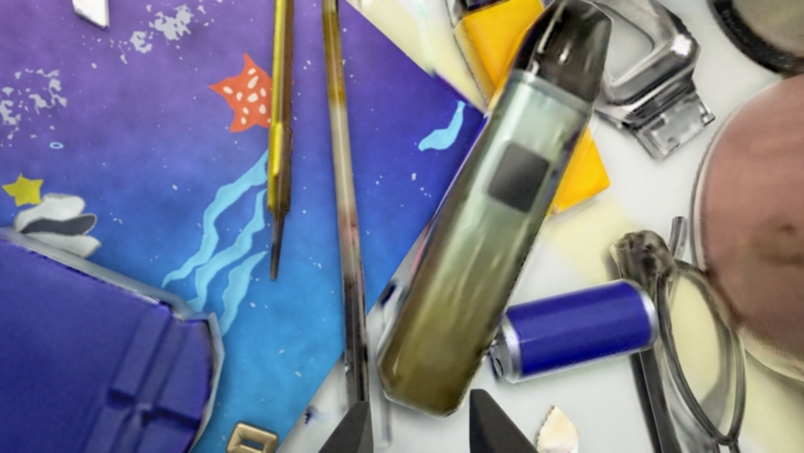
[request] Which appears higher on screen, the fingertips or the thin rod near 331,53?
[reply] The thin rod near 331,53 is higher in the 2D image.
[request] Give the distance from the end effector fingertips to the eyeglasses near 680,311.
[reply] Around 9.5 centimeters to the eyeglasses near 680,311.
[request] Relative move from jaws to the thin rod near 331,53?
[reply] 2.3 centimeters left, 6.3 centimeters up and 6.5 centimeters forward to reach the thin rod near 331,53.
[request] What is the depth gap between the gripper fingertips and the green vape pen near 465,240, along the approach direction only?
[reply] 4.2 centimeters.
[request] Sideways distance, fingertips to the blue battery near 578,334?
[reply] I'd say 4.4 centimeters right.
